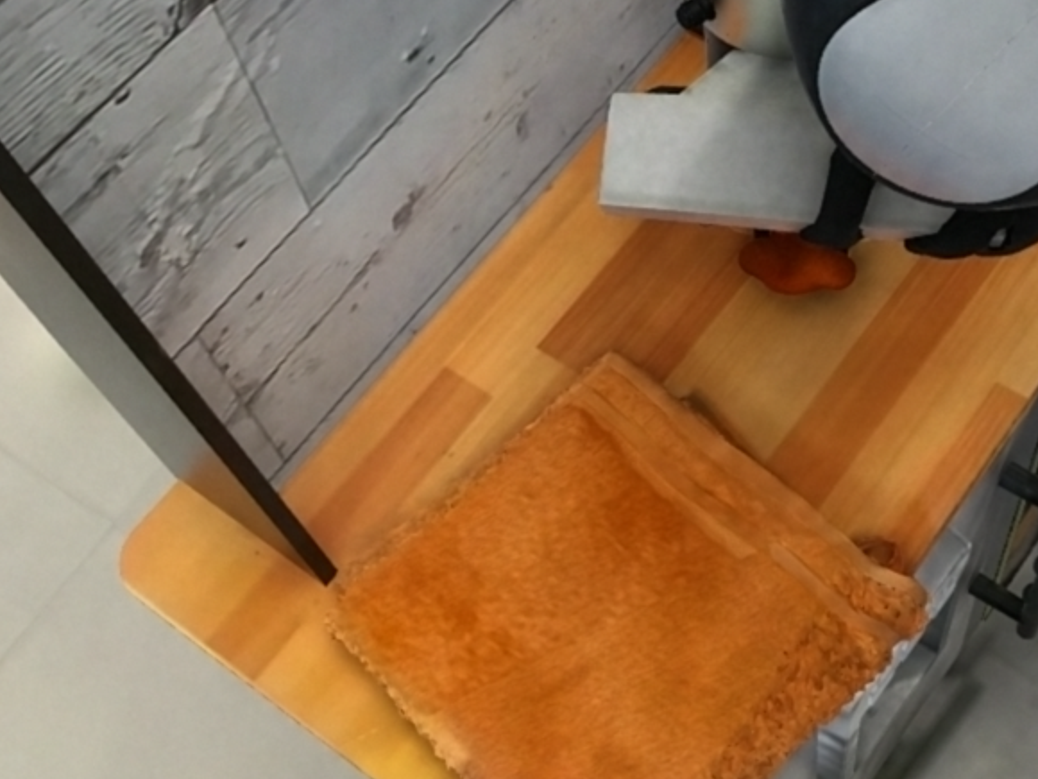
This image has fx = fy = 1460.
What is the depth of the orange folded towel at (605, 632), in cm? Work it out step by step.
Real size ~ 17.6 cm
Edges: (449, 769), (779, 480)
Size in the image = sqrt((779 - 449)**2 + (769 - 480)**2) = 439 px
Distance = focal length * real size / size in the image = 1460 * 17.6 / 439 = 58.5 cm
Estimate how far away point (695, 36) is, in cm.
74.5
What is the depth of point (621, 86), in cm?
72.3
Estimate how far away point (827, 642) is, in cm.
56.1
